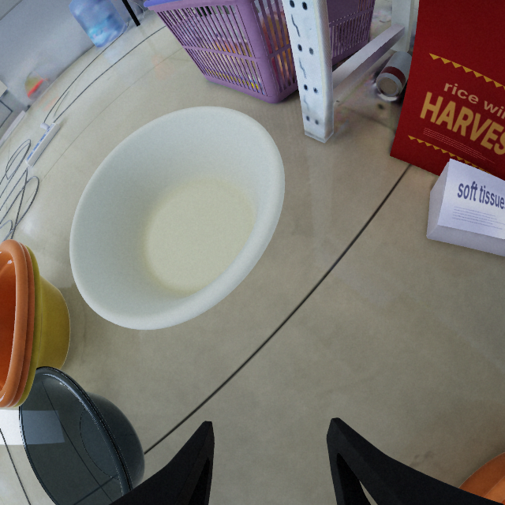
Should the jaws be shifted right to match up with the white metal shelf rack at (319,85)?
yes

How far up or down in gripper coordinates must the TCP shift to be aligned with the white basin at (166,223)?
up by 5.7 cm

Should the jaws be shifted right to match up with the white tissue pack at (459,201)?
yes

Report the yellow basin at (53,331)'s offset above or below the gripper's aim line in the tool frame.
down by 10.1 cm

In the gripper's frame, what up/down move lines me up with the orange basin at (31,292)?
down by 2.0 cm

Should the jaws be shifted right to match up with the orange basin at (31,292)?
no

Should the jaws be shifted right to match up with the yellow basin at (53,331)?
no

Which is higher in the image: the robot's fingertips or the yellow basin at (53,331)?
the yellow basin at (53,331)

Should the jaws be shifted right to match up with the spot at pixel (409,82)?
yes

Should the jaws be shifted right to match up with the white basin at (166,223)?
no

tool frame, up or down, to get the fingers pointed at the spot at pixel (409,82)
up

